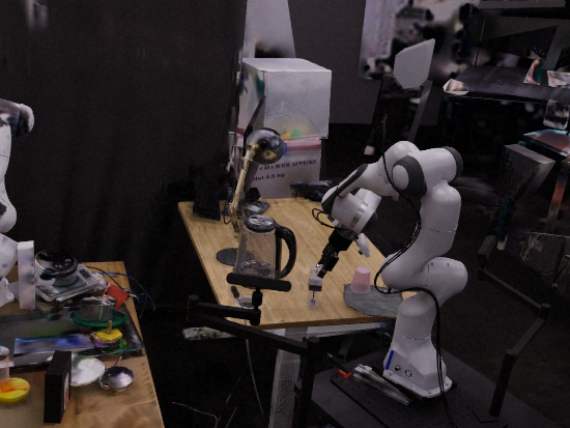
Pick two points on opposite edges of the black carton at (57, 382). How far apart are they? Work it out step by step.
Real size ~ 19.7 cm
Edges: (56, 423), (59, 350)
Size in the image = sqrt((59 - 56)**2 + (423 - 350)**2) = 73 px
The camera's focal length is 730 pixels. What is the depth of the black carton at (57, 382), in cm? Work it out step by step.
Distance from the camera = focal length * real size / size in the image = 730 * 19.7 / 73 = 197.0 cm
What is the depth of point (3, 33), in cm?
303.6
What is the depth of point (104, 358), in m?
2.30
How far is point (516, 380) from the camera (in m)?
3.66
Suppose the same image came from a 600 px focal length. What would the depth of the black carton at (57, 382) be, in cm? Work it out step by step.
Distance from the camera = focal length * real size / size in the image = 600 * 19.7 / 73 = 161.9 cm
